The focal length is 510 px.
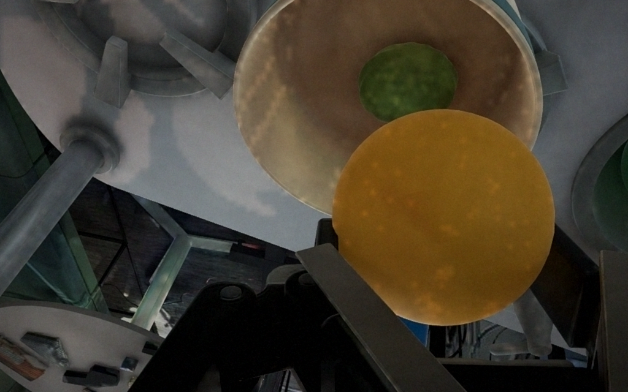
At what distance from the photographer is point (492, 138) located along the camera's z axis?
136mm

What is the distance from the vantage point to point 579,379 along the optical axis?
0.304ft

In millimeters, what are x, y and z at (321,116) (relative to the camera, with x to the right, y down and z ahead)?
(4, -44, 281)

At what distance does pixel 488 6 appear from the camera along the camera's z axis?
6.59 inches

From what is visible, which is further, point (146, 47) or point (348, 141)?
point (146, 47)

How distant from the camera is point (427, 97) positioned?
0.226m

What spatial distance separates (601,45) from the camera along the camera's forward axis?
254mm

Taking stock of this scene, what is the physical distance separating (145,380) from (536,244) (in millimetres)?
99

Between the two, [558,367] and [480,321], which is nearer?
[558,367]

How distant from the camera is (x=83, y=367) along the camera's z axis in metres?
1.837

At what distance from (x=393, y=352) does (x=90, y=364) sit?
198.1cm

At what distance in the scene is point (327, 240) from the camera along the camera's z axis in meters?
0.148

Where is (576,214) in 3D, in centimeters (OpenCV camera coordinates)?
(16.9, 1.2, 32.9)

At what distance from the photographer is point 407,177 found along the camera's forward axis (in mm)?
131

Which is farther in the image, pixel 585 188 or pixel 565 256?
pixel 585 188

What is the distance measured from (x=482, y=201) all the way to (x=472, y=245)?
0.011m

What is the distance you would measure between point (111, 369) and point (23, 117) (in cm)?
90.2
